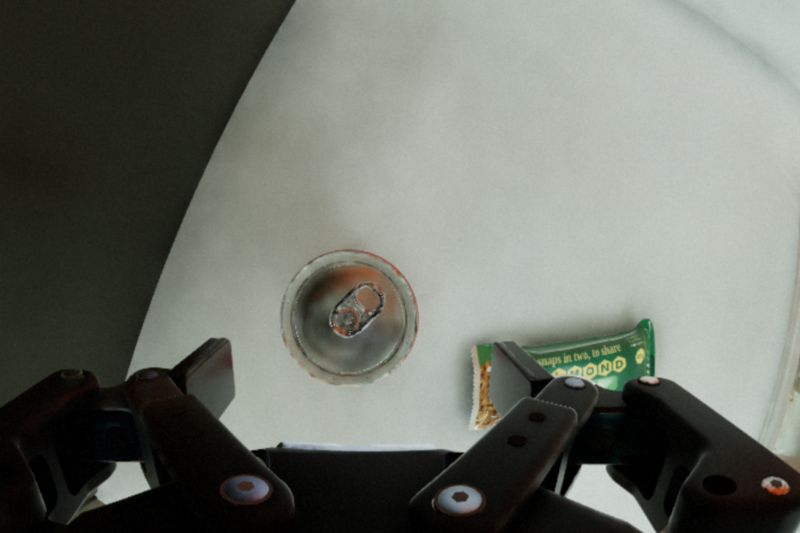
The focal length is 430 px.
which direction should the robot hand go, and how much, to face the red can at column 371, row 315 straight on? 0.003 m right and 0.012 m up
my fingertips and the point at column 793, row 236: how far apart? 0.436 m
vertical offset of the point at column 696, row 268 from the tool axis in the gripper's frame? 0.008 m up
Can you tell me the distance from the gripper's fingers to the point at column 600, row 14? 0.347 m
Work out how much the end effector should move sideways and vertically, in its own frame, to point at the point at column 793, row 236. 0.416 m right and 0.031 m up
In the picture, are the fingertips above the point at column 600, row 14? no
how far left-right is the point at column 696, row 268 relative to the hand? 0.258 m right
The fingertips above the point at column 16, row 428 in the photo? yes
